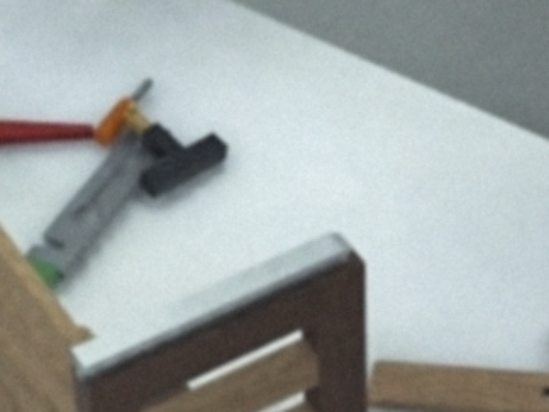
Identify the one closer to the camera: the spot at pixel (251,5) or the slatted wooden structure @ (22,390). slatted wooden structure @ (22,390)
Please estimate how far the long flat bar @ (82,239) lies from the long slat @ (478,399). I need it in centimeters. 20.2
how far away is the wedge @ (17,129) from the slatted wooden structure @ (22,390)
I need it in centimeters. 32.5
